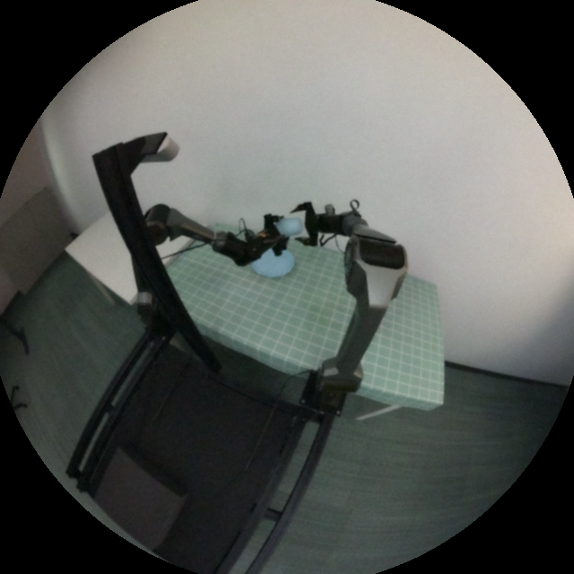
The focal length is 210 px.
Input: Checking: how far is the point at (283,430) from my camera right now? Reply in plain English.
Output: The depth is 48.1 centimetres.
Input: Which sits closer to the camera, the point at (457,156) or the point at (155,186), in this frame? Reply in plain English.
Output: It looks like the point at (457,156) is nearer.
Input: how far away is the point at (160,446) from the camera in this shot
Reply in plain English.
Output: 39.8 centimetres.
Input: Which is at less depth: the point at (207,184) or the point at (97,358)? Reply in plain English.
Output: The nearer one is the point at (207,184).
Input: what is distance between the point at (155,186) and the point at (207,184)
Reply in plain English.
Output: It comes to 45.7 centimetres.
